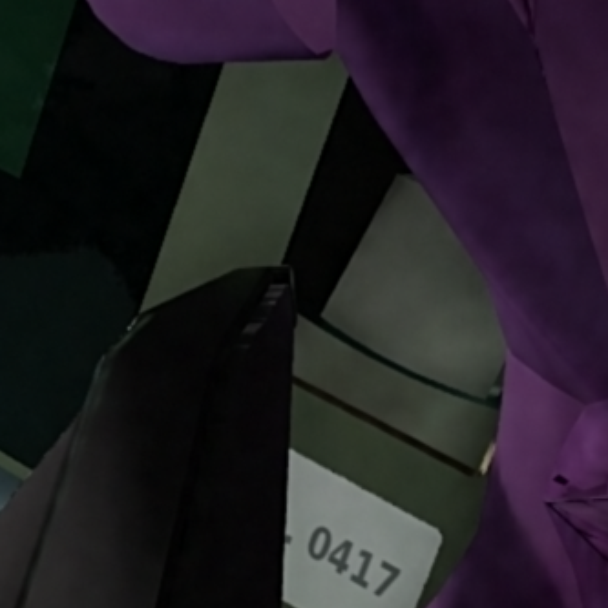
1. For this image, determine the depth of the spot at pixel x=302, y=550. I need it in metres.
0.149 m.
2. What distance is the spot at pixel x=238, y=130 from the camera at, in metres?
0.148 m.
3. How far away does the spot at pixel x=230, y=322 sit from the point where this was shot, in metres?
0.086 m.
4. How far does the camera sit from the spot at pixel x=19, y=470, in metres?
0.167 m.
